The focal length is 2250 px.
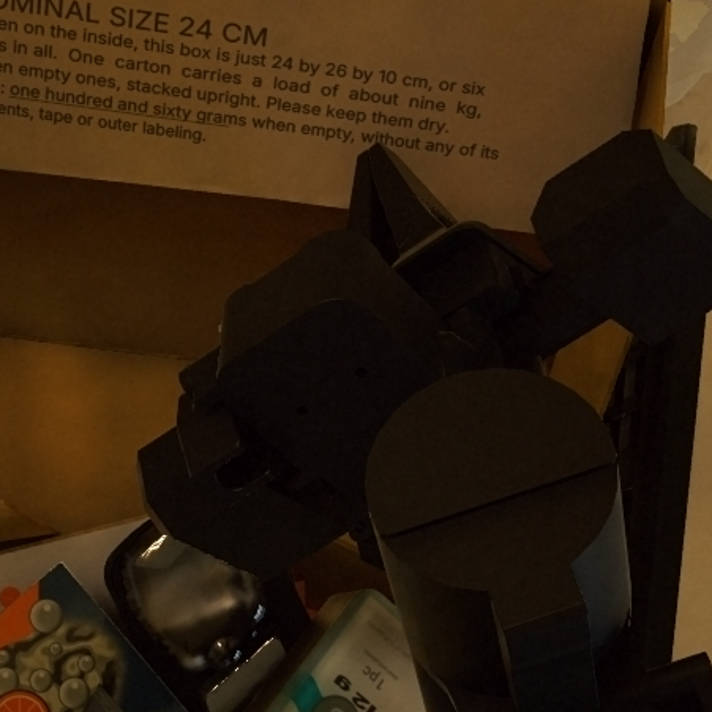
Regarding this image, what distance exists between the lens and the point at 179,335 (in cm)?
87.3

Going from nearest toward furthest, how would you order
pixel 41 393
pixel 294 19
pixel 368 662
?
pixel 294 19 → pixel 368 662 → pixel 41 393

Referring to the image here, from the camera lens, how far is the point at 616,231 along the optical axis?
59.1 centimetres

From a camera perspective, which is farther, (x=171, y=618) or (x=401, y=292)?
(x=171, y=618)

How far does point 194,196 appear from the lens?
80.6 centimetres

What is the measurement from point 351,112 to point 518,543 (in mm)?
268

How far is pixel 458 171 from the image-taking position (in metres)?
0.742

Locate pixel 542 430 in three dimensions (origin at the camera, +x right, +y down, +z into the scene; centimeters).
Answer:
(4.2, 1.7, 51.0)

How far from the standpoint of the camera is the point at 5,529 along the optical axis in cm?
86.1

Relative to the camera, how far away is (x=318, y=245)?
58.4 centimetres

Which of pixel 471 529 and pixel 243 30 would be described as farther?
pixel 243 30

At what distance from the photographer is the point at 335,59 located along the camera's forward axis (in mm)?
722

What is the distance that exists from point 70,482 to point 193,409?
11.99 inches

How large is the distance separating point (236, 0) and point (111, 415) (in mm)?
227

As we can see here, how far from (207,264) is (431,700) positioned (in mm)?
297

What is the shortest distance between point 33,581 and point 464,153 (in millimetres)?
239

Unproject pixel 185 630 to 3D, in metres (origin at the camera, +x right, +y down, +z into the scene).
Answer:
(-0.061, 0.097, 0.802)

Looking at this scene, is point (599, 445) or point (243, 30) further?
point (243, 30)

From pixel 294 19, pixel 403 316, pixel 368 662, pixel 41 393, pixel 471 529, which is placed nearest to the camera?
pixel 471 529

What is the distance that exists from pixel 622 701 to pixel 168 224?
34.3 cm

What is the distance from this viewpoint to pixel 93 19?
0.719 meters

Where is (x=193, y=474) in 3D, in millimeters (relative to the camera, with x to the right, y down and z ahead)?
(-42, 31, 586)

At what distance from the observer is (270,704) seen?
2.513 ft
